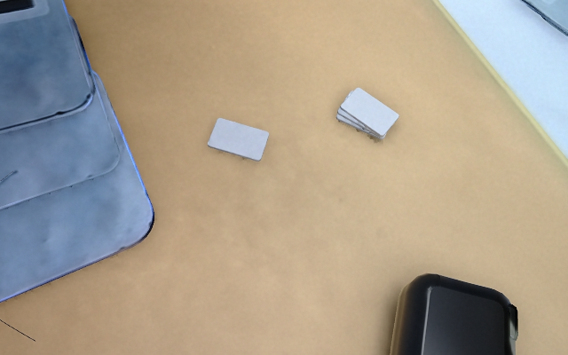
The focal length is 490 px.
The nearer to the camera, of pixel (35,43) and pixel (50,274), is pixel (50,274).
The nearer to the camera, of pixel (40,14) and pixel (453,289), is pixel (453,289).
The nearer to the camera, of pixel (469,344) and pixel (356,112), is pixel (469,344).
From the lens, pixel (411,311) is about 234 mm away.
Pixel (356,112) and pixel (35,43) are 203 mm apart.
